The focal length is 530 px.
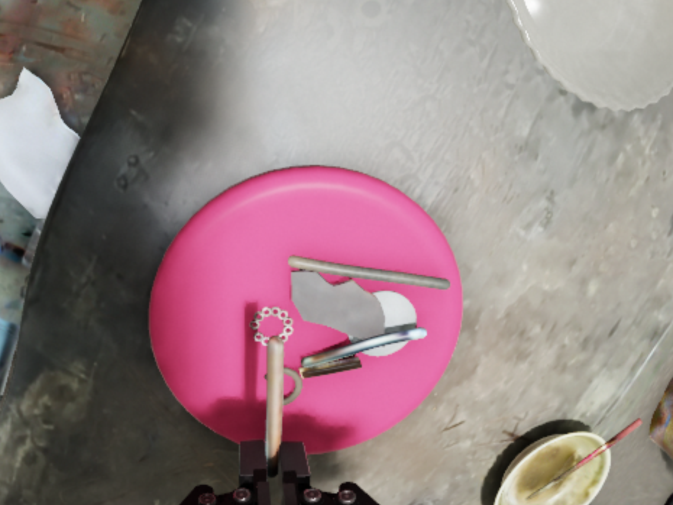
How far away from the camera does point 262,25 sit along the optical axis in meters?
0.17

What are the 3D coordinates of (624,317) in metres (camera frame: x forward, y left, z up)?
(0.238, -0.144, -0.031)

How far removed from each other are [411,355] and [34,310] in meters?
0.15

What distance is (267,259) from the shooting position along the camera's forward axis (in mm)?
188

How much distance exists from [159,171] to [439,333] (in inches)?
4.88

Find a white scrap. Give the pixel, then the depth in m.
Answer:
(19, 148), 0.235 m

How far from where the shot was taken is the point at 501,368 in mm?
233

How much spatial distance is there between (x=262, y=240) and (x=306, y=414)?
3.02 inches

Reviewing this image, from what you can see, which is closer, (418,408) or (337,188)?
(337,188)

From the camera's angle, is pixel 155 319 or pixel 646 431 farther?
pixel 646 431

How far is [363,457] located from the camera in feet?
0.78

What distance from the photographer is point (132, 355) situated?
0.20 metres

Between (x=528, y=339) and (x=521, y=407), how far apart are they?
0.125 ft

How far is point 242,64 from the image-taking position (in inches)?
6.84

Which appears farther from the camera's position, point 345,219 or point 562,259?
point 562,259

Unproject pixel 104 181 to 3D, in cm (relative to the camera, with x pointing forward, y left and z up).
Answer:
(17.8, 8.3, 2.6)

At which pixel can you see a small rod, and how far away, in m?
[274,440], 0.160 m

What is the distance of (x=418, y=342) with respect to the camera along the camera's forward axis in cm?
20.9

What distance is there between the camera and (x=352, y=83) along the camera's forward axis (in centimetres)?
18.2
